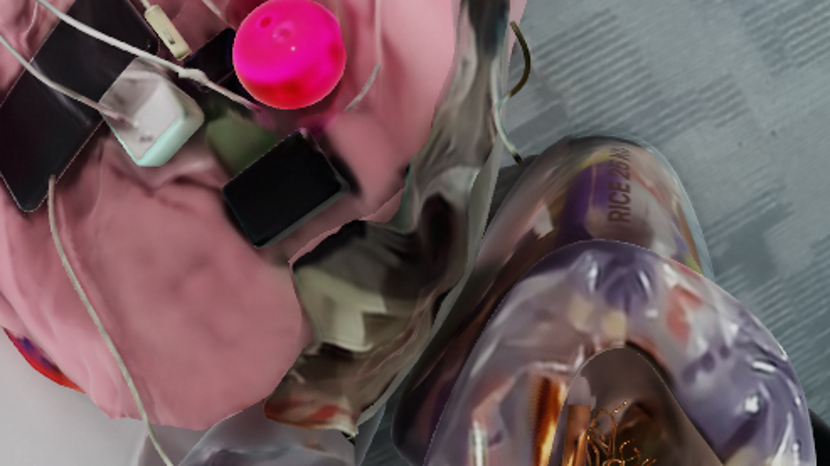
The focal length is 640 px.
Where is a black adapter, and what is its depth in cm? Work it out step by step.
Pixel: (305, 175)
Opposite edges: (259, 158), (306, 221)
Span in pixels = sqrt((306 - 259)**2 + (221 - 158)**2) = 79 px
Actual span ~ 4.0 cm
Distance from the camera = focal length * actual span / span in pixels = 640 * 4.0 / 79 = 32.4 cm
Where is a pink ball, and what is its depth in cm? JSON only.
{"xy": [303, 46], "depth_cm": 26.7}
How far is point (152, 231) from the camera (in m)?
0.319
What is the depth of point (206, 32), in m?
0.308
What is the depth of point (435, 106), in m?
0.306
